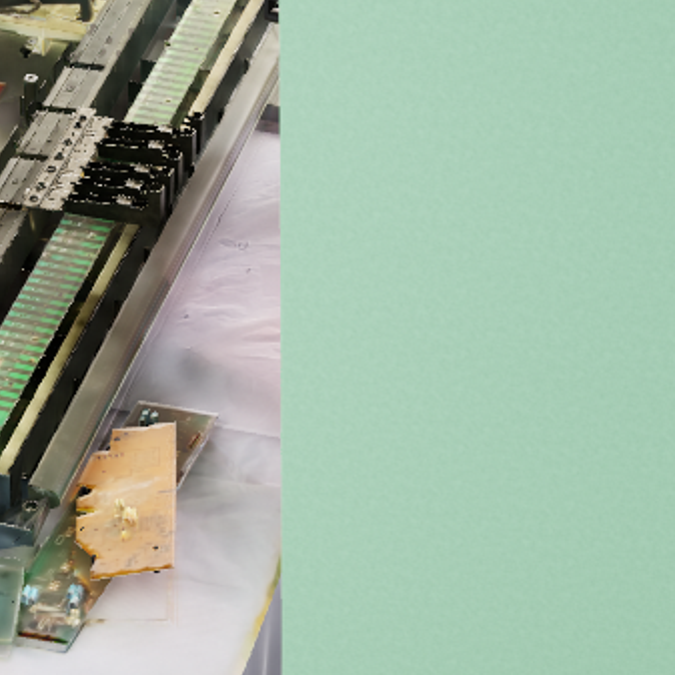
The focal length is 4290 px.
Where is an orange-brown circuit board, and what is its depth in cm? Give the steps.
Position in the image: (115, 507)
Opposite edges: (76, 501), (173, 501)
Apparent span = 173 - 76 = 97 px
Physical span ≈ 8.4 cm
Depth = focal length * physical span / apparent span = 4290 * 8.4 / 97 = 371.5 cm
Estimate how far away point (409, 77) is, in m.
2.21
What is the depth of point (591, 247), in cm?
223.6
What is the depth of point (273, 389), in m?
3.74
